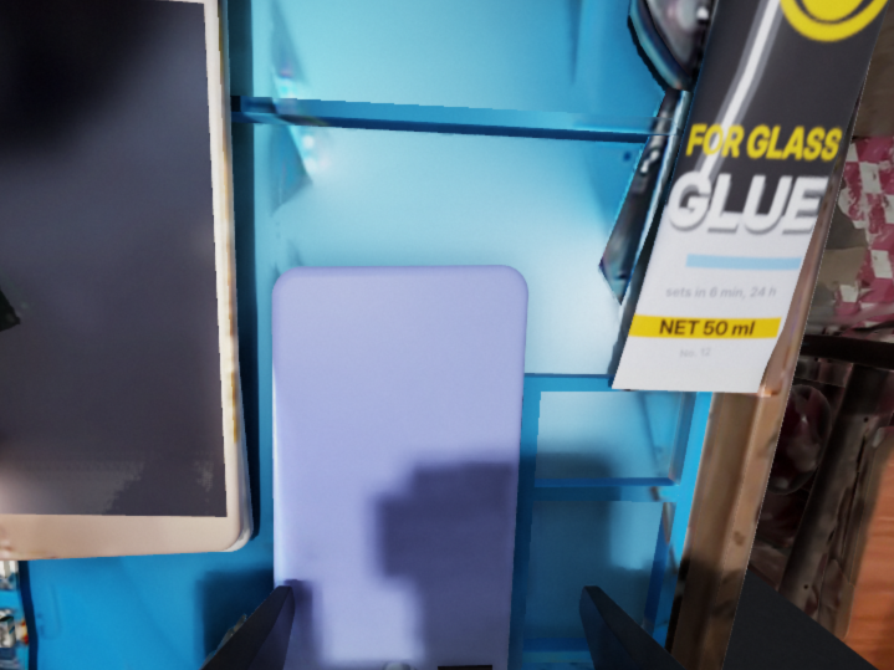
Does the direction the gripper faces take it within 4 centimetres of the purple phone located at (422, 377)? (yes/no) No
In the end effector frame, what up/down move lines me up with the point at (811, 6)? Up 14.3 centimetres
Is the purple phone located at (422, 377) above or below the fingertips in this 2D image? Above
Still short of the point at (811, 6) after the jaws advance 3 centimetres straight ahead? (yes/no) No
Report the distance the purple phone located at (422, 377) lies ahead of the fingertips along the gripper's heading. Approx. 1.5 centimetres
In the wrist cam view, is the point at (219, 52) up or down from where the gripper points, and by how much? Up 13.9 centimetres
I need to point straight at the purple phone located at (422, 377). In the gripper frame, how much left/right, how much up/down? Left 0.5 centimetres / up 6.5 centimetres
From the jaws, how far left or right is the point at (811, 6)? Right 7.1 centimetres
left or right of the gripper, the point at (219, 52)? Left
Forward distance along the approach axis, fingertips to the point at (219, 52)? Approx. 2.7 centimetres
